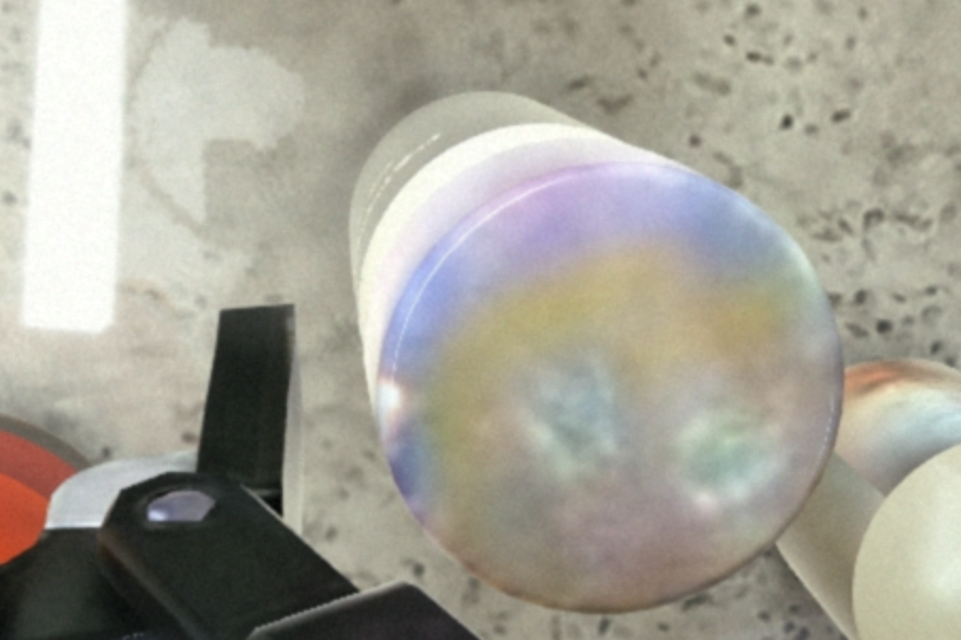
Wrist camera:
left or right for the surface at (959,77)
Format: JSON
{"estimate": "right"}
How far does the surface at (768,570) sit to either side of the jaws in inches? Format: JSON Positive means right.
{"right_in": 1.8}
How much further along its pointing direction must the tool tip go to reach the level of the surface at (768,570) in inches? Format: JSON
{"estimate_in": 3.9}
From the fingertips, how far forward (along the gripper axis) is the surface at (959,77) in inches? Format: JSON
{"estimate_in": 4.7}
